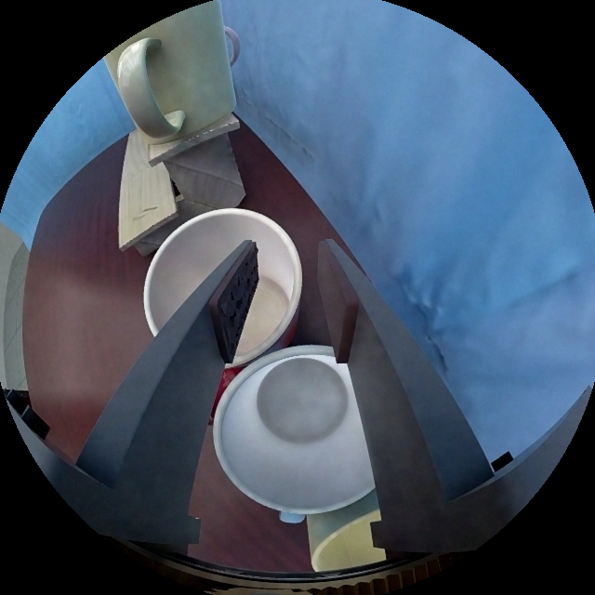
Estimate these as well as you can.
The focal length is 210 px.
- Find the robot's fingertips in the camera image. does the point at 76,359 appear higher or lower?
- In the camera image, the point at 76,359 appears lower than the robot's fingertips.
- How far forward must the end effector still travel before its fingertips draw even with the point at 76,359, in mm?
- 14 mm from the fingertips.
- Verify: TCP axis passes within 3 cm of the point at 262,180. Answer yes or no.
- no
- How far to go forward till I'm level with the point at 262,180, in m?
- 0.18 m or so.
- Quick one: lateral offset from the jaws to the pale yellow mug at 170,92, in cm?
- 7 cm to the left, approximately.
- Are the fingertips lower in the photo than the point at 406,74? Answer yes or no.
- Yes.
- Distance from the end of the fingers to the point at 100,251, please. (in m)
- The fingertips are 0.29 m from the point at 100,251.
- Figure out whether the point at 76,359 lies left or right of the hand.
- Should be left.
